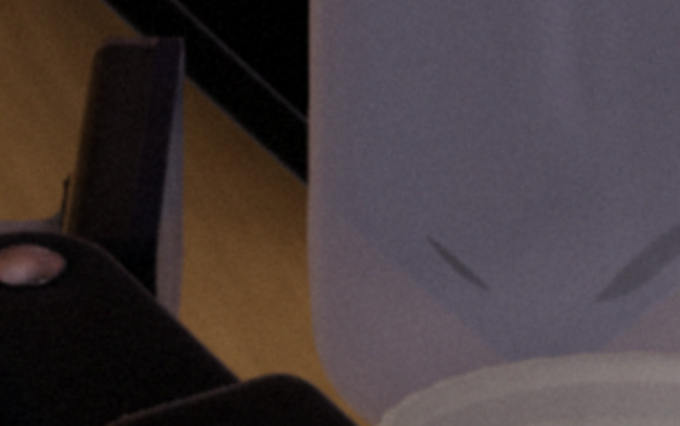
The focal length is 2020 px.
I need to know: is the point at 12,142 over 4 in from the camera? Yep
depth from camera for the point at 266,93 Approx. 7.9 in
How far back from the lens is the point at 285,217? Approx. 10.6 in
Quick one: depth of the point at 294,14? Approx. 10.3 in
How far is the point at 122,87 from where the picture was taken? Approx. 5.9 in
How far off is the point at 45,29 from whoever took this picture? Approx. 10.4 in
